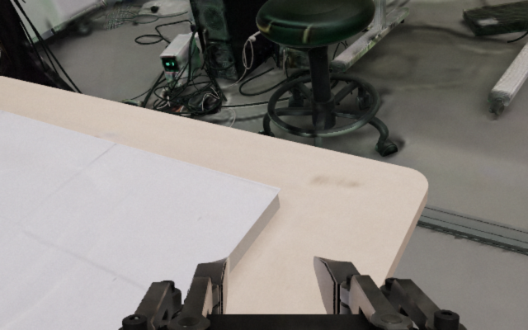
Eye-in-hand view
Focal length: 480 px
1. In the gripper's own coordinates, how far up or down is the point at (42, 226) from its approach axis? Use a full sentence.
For the arm to point straight at the point at (42, 226), its up/down shift in the gripper frame is 0.9 inches down.
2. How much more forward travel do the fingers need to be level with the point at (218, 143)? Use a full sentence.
The point at (218, 143) lies ahead of the gripper tips, along the gripper axis, by 11.0 inches.
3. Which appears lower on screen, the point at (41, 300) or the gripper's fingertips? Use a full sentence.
The point at (41, 300) is lower in the camera image.
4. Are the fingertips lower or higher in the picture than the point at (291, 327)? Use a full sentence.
The fingertips are higher in the picture.
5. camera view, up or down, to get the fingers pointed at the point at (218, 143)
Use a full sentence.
To point straight at the point at (218, 143), the robot's hand shifts in its camera picture up.
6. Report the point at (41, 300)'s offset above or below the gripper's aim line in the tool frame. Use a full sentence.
The gripper-frame vertical offset from the gripper line to the point at (41, 300) comes out to 2.5 inches down.
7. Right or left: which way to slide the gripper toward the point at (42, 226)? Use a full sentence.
For alignment with the point at (42, 226), the direction of travel is left.
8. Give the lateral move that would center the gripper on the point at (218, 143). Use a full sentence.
The side offset from the fingertips to the point at (218, 143) works out to 1.8 inches to the left.
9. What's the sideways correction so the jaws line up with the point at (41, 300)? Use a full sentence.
The sideways correction needed to align the end effector with the point at (41, 300) is 6.4 inches to the left.
